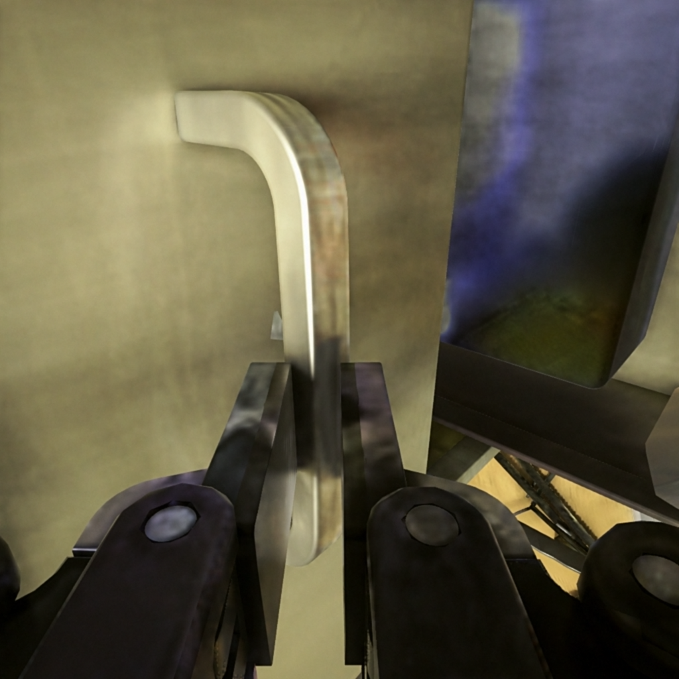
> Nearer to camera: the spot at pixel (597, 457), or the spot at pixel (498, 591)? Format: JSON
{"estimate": "spot at pixel (498, 591)"}
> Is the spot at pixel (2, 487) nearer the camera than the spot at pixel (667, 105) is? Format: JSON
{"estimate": true}
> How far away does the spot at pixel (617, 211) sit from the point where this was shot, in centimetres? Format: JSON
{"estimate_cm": 27.9}
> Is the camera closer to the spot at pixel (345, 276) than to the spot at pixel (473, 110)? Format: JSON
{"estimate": true}
